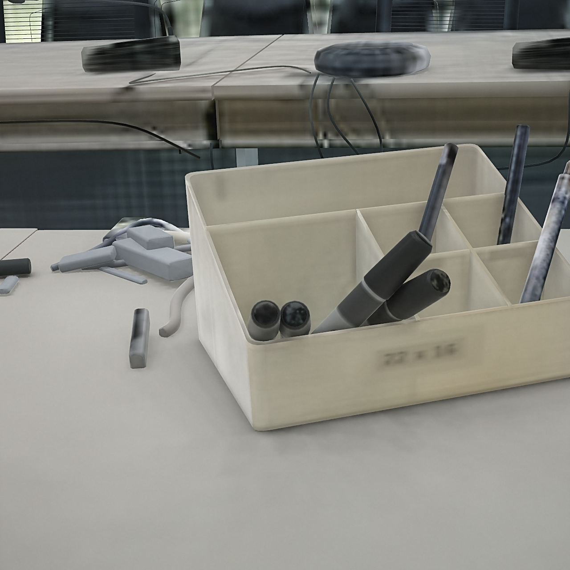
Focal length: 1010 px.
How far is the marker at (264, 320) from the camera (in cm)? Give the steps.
Physical span: about 1.7 cm
Opposite edges: (249, 318), (280, 322)
Span in pixels = sqrt((280 - 249)^2 + (322 - 318)^2) = 31 px
Depth = focal length * physical span / span in pixels = 1010 * 1.7 / 31 = 55.4 cm
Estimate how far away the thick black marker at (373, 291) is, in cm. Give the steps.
Physical span: about 1.8 cm
Opposite edges: (362, 280), (384, 301)
Span in pixels = sqrt((384 - 362)^2 + (301 - 280)^2) = 30 px
Depth = focal length * physical span / span in pixels = 1010 * 1.8 / 30 = 60.6 cm
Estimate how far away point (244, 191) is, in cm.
70.7
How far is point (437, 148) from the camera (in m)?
0.742
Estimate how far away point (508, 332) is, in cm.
61.9
